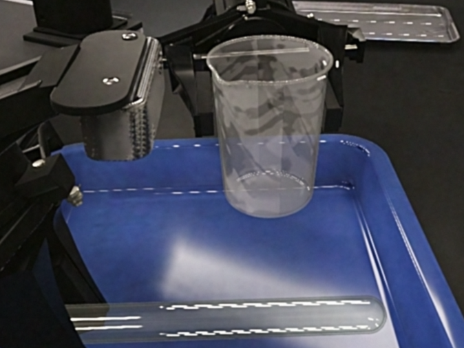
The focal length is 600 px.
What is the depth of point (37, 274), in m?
0.238
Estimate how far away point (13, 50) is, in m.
0.737
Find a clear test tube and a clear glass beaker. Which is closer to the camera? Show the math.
Clear test tube: at (150, 320), depth ≈ 28.5 cm
Clear glass beaker: at (283, 71), depth ≈ 41.2 cm
Compare the depths: 28.5 < 41.2
Closer to the camera: clear test tube
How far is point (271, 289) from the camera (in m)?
0.389
